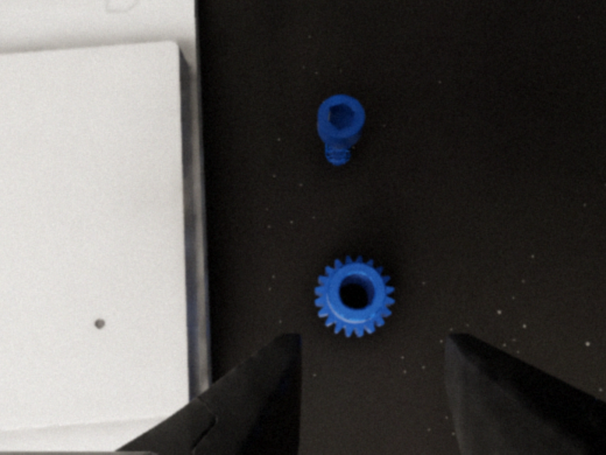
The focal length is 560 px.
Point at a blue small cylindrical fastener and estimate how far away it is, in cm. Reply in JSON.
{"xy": [340, 132], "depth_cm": 14.8}
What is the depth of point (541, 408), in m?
0.07
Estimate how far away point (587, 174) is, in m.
0.17
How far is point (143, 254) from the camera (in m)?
0.15
